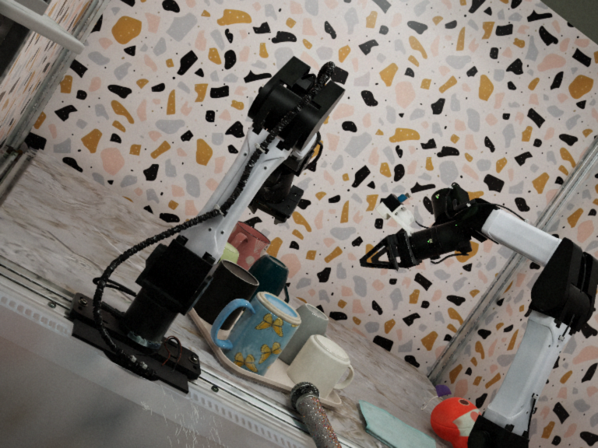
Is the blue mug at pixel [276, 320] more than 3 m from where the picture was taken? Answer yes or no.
no
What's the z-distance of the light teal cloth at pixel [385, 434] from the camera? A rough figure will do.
~1.4 m
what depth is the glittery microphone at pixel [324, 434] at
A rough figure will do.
~1.2 m
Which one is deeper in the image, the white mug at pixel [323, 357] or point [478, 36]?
point [478, 36]
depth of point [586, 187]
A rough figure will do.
~2.1 m
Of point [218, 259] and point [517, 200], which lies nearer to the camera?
point [218, 259]
